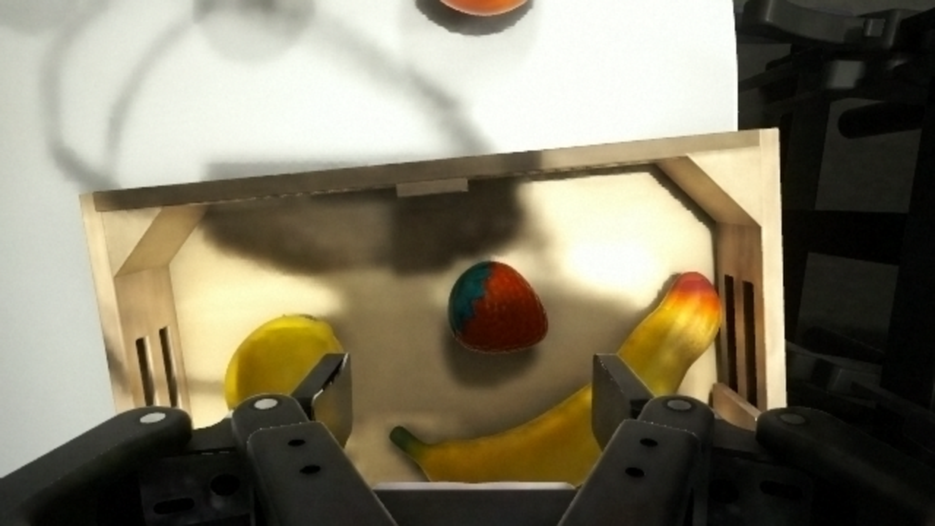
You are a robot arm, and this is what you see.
The gripper should point straight at the point at (126, 133). How far must it move in each in-plane direction? -> left: 0.176 m / up: 0.079 m
The gripper should point straight at the point at (427, 437). How far must it move in each in-plane direction? -> left: 0.023 m / down: 0.081 m
The gripper should point straight at the point at (723, 285). How far must it move in each in-plane direction? -> right: 0.128 m / up: 0.002 m
What's the remaining forward stroke to the red strawberry toy at pixel (500, 326)? -> 0.102 m
Question for the scene: gripper goes 0.17 m ahead in its facing direction — is the point at (723, 285) still beyond it? (Y/N) -> N
If the jaws kept going straight ahead, would they pass within 0.033 m of the red strawberry toy at pixel (500, 326)? (Y/N) -> Y
